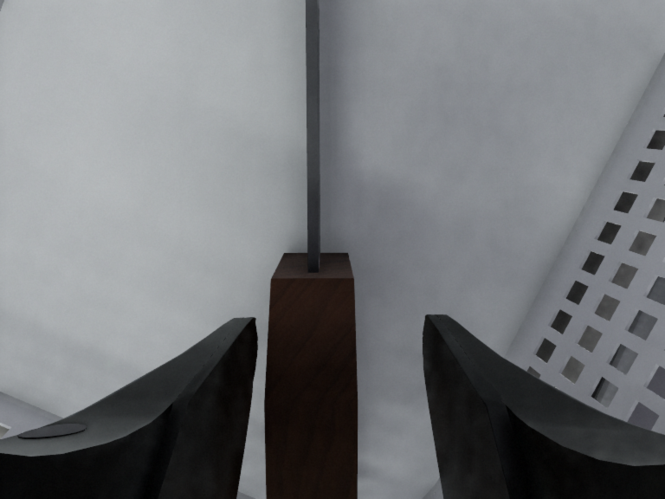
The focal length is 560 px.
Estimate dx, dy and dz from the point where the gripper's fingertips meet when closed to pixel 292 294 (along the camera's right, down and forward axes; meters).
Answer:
(-0.012, -0.002, 0.002)

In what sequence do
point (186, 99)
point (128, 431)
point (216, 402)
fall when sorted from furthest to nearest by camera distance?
point (186, 99) > point (216, 402) > point (128, 431)

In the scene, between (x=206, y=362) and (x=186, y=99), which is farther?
(x=186, y=99)

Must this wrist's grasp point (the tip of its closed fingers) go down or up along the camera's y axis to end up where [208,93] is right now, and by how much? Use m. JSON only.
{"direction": "up", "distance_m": 0.064}

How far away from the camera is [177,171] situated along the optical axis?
0.187 meters

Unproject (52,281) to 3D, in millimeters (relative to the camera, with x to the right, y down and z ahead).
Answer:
(-96, 11, 192)

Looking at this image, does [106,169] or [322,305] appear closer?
[322,305]

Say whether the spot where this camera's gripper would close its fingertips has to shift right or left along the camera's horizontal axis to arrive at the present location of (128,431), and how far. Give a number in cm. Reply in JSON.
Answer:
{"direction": "left", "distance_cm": 2.7}

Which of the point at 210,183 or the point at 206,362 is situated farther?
the point at 210,183

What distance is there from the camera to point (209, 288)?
0.633ft

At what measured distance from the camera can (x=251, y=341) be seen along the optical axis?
0.469 feet

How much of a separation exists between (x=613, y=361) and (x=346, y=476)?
15.9 cm

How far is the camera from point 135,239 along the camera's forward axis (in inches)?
7.49

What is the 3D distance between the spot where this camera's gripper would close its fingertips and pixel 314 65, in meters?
0.062

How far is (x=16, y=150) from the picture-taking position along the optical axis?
18.5cm

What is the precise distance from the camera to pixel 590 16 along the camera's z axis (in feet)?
0.593

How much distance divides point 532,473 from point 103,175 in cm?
16.2

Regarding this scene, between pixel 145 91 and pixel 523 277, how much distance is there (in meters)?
0.141

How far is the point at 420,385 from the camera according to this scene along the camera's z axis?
199mm

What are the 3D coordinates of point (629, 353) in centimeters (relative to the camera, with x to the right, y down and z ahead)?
(12.7, 4.5, 24.0)

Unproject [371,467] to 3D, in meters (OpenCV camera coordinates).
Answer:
(0.014, 0.079, 0.203)

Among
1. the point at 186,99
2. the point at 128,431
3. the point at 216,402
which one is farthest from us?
the point at 186,99

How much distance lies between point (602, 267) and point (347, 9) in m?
0.113

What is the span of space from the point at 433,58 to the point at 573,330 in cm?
9.7

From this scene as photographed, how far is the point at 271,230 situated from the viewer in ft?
0.624

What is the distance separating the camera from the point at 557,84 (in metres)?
0.184

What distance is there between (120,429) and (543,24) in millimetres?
173
